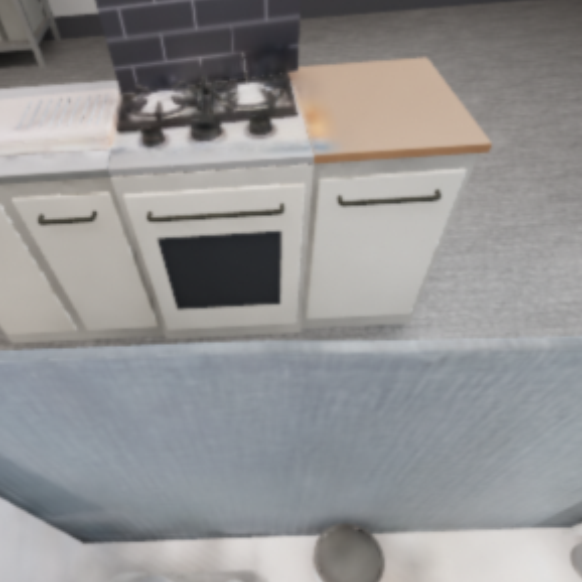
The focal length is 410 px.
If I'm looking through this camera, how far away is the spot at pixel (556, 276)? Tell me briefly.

About 1.416 meters.

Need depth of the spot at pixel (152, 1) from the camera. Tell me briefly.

Depth: 1.009 meters.

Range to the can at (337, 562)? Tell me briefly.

It's 0.318 meters away.

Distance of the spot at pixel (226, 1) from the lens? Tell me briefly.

Approximately 1.044 meters.

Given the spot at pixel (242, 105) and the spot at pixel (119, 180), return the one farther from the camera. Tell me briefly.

The spot at pixel (242, 105), by depth.

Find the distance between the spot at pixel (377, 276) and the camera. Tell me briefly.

It's about 1.113 meters away.

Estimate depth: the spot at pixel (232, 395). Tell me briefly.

Maybe 0.190 meters.

